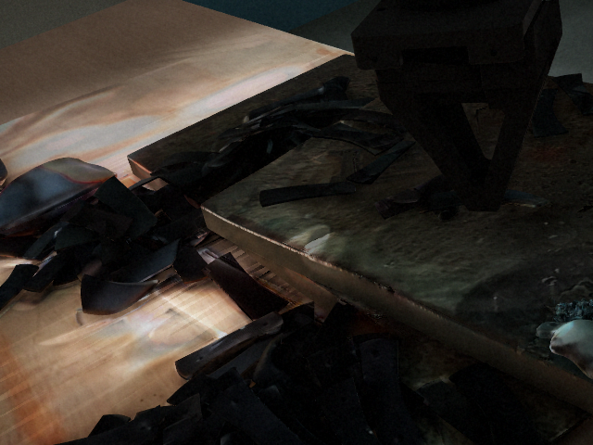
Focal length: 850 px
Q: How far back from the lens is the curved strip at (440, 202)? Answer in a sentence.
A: I'd say 401 millimeters.
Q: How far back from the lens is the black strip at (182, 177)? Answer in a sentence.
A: I'd say 559 millimeters.
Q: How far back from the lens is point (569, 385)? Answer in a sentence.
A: I'd say 333 millimeters.
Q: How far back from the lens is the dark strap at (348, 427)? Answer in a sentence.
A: I'd say 346 millimeters.
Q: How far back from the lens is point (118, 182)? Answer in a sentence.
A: I'd say 569 millimeters.
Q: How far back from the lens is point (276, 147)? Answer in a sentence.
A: I'd say 562 millimeters.
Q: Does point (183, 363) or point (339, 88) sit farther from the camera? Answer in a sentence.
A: Point (339, 88) lies farther out.
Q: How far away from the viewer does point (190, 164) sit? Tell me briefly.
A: Approximately 586 millimeters.
